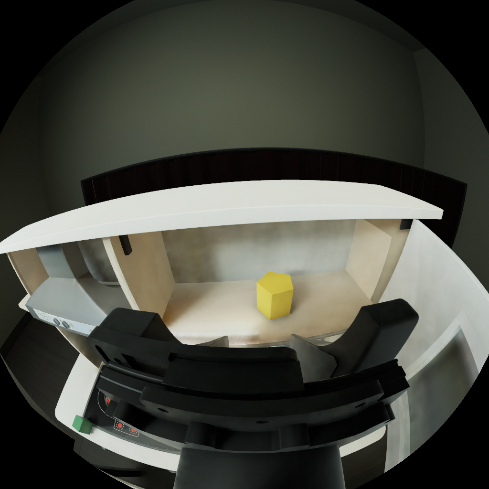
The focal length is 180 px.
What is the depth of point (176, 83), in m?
0.978
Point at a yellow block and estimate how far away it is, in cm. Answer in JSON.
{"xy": [282, 290], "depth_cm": 18.0}
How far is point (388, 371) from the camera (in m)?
0.028
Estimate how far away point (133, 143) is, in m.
1.168
